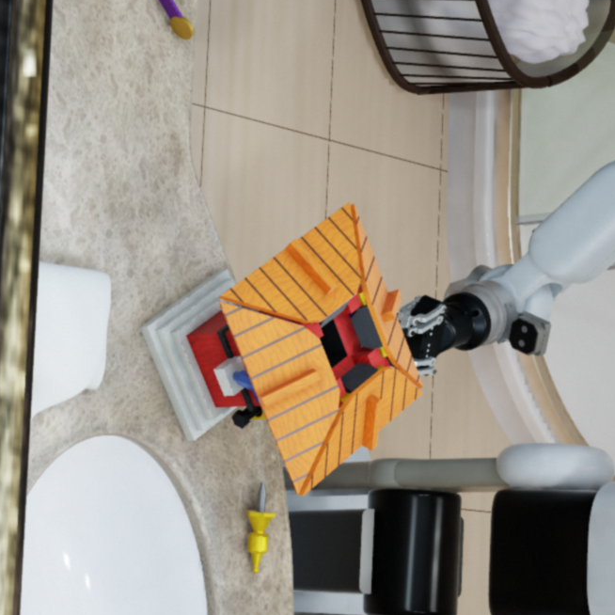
For the pinnacle near (261, 546) versus pixel (402, 187), the deeper object is pixel (402, 187).
For pixel (561, 433) versus the orange plank-lined panel near (376, 409), the deeper object is pixel (561, 433).
Looking at pixel (7, 200) and pixel (243, 409), the one further back is pixel (243, 409).
The scene depth at the temple near (291, 342) is 2.27 metres.
